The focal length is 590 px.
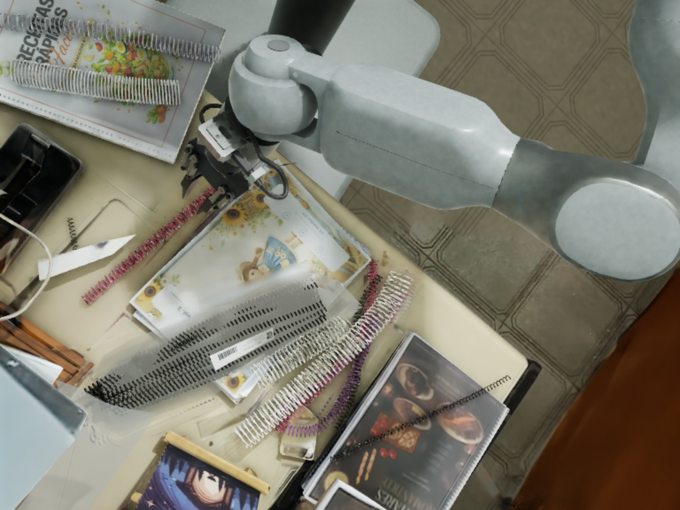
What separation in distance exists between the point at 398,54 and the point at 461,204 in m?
0.977

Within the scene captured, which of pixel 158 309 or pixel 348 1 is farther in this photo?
pixel 348 1

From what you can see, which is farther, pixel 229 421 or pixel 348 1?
pixel 348 1

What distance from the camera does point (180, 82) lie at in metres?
0.861

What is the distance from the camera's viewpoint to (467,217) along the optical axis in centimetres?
176.6

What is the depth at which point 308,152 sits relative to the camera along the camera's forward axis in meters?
1.384

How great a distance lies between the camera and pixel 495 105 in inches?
70.39

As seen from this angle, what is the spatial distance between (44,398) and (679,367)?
1.620 meters

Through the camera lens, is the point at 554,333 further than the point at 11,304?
Yes

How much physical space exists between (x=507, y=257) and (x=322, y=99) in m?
1.342

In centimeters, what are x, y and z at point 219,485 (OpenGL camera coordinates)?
(-16.7, -31.9, -82.2)

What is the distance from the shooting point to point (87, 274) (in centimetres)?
84.8

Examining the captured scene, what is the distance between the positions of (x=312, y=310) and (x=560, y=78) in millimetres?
1352

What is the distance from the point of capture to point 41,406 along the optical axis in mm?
607

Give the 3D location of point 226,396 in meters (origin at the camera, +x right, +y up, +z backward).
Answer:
(-0.171, -0.212, -0.893)

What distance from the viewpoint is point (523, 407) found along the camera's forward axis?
1.806 m

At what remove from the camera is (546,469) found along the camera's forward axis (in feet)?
5.741
